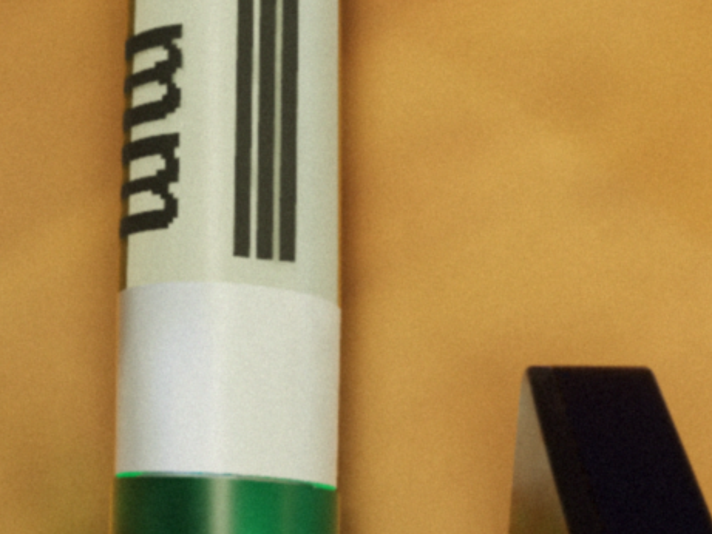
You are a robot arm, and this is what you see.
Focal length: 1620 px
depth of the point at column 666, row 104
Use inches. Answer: 5.8
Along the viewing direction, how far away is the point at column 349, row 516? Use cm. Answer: 13.6
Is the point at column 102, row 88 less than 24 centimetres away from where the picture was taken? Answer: yes
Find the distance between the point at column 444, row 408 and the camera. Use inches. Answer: 5.5
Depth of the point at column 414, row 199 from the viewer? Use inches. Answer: 5.6
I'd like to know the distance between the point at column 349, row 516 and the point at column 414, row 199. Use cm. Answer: 2.8
